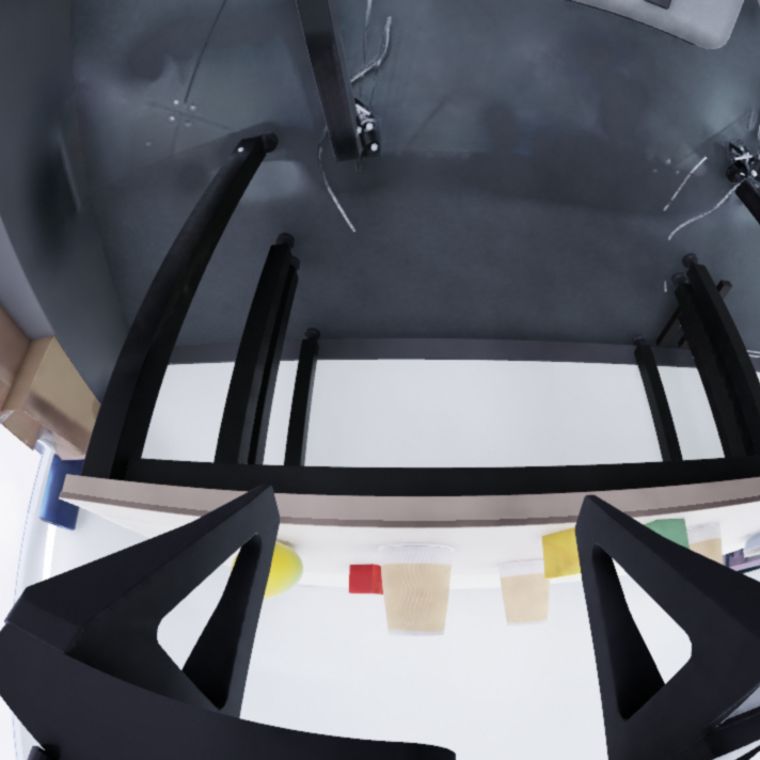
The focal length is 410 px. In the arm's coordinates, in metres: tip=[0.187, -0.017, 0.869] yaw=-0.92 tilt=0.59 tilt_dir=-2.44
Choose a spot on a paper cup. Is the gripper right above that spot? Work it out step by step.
Paper cup: pixel (425, 573)
Where the gripper would land: (430, 17)
Offset right in the image ≈ -0.002 m
Offset up in the image ≈ -0.251 m
Image right, in the arm's axes = (cos(yaw), sin(yaw)) = (cos(-0.92), sin(-0.92)) = (0.606, -0.796)
Image up, in the arm's axes = (-sin(yaw), cos(yaw)) = (0.796, 0.606)
Move = offset right × image right + offset up × image up = -0.002 × (0.606, -0.796) + (-0.251) × (0.796, 0.606) = (-0.201, -0.151) m
New position = tip + move = (0.187, -0.017) + (-0.201, -0.151) = (-0.014, -0.168) m
Distance to move = √((-0.201)² + (-0.151)²) = 0.251 m
Lined up (within 0.02 m)? 0.251 ≥ 0.02, so no
